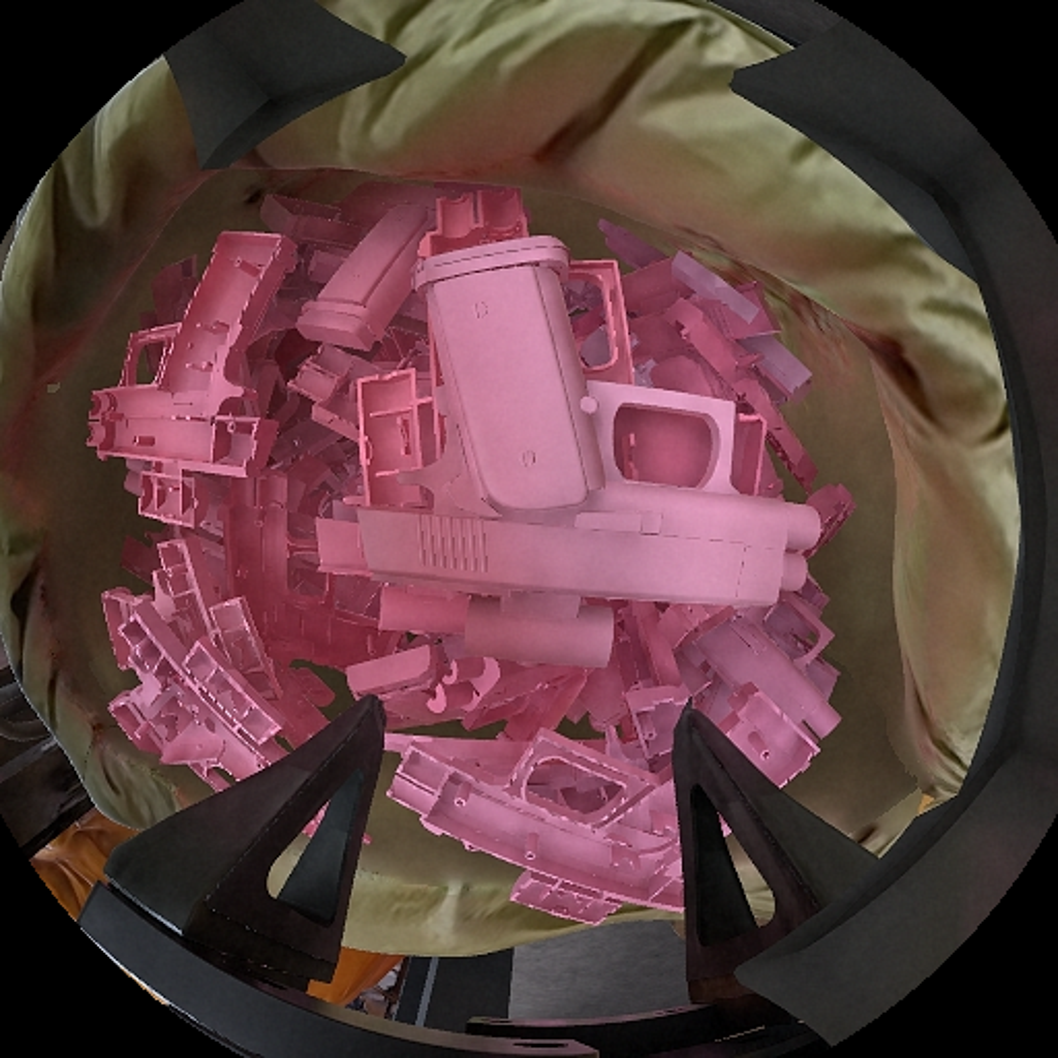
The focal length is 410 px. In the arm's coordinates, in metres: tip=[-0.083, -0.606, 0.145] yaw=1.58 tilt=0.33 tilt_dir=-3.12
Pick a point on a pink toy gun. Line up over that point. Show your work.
Pink toy gun: at (527, 517)
Spot straight below the gripper: (540, 577)
Gap right in the image: about -0.005 m
Gap up in the image: about 0.049 m
Image right, in the arm's axes = (cos(yaw), sin(yaw)) = (cos(1.58), sin(1.58)) = (-0.009, 1.000)
Image up, in the arm's axes = (-sin(yaw), cos(yaw)) = (-1.000, -0.009)
Move = gap right * image right + gap up * image up = -0.005 * (-0.009, 1.000) + 0.049 * (-1.000, -0.009) = (-0.049, -0.005) m
Goal = tip + move = (-0.083, -0.606) + (-0.049, -0.005) = (-0.132, -0.611) m
Distance to move = sqrt((-0.049)^2 + (-0.005)^2) = 0.049 m
Lined up before the move (within 0.02 m)? 0.049 >= 0.02, so no
